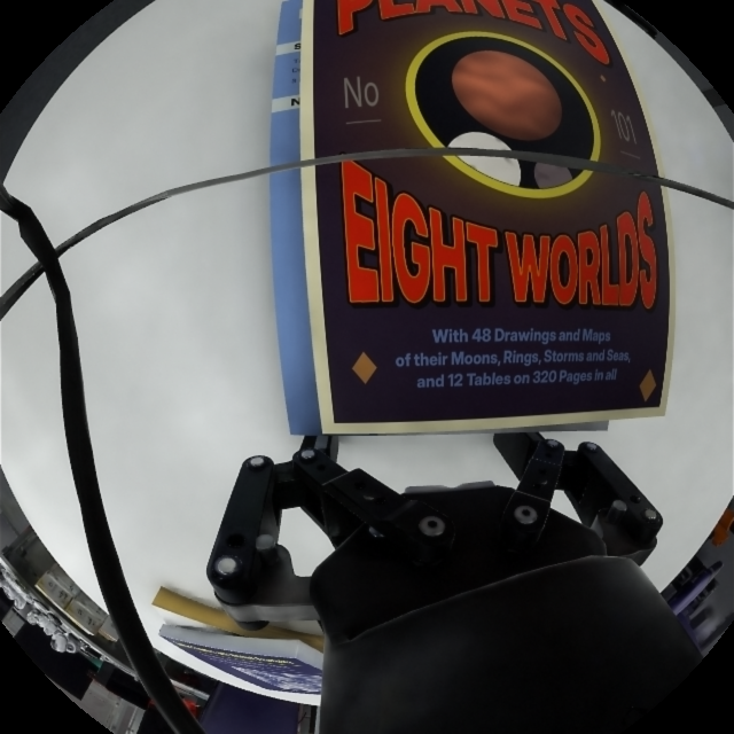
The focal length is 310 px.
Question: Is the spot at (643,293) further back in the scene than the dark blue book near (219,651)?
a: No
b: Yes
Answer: a

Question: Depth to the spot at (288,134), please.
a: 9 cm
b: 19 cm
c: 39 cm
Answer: a

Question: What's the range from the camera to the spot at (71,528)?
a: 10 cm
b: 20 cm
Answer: b

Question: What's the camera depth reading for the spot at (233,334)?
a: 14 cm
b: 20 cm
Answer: a

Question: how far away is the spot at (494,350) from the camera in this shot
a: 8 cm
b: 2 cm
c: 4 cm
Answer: a

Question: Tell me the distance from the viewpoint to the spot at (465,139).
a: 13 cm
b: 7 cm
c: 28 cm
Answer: b

